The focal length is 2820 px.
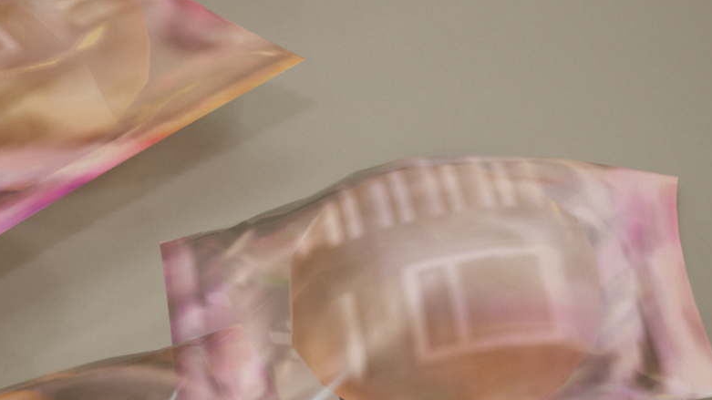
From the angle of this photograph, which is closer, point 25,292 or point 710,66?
point 25,292

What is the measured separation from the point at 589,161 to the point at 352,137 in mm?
45

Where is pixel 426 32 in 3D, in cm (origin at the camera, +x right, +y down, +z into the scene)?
(1.4, -3.3, 55.5)

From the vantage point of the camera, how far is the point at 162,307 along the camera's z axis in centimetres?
49.5

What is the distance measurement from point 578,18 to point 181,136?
3.29 inches

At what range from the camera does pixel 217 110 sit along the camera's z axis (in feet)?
1.77

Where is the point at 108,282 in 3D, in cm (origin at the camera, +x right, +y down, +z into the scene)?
(-4.4, 1.5, 50.1)

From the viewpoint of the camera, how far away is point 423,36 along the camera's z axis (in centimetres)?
55.3

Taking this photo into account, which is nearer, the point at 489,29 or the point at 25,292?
the point at 25,292

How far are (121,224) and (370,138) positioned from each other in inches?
2.00

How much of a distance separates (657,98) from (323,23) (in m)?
0.07

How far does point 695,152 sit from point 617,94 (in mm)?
23

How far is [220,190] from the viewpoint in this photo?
0.52 metres

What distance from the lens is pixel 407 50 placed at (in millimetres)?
550

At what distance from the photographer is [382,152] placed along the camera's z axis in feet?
1.73

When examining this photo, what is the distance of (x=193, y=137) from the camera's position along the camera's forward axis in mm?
532

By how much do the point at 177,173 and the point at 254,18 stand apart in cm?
5.0

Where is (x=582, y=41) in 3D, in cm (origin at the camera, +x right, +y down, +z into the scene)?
(4.4, -3.1, 55.0)

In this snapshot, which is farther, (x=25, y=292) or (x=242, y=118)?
(x=242, y=118)

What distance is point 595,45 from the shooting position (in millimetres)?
549

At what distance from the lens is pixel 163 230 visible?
0.51 meters
